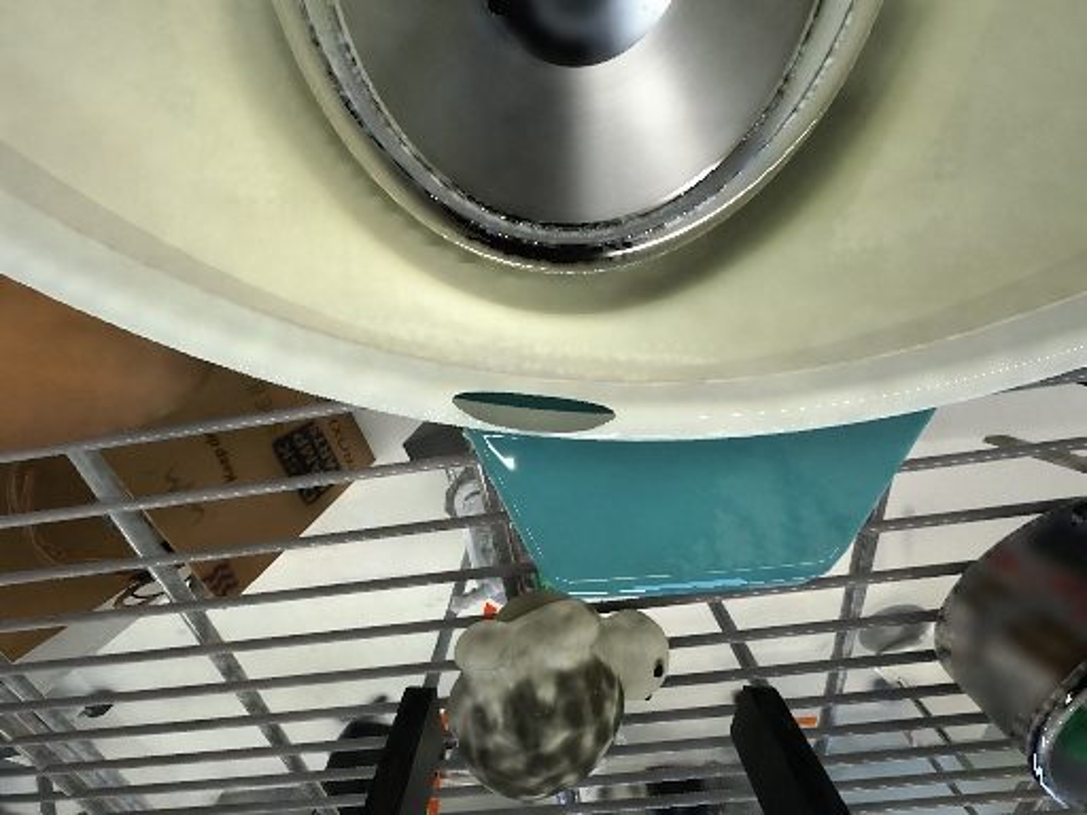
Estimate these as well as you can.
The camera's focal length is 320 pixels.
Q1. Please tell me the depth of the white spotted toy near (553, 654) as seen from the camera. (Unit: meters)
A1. 0.077 m

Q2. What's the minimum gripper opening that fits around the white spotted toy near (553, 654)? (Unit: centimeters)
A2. 4.5 cm

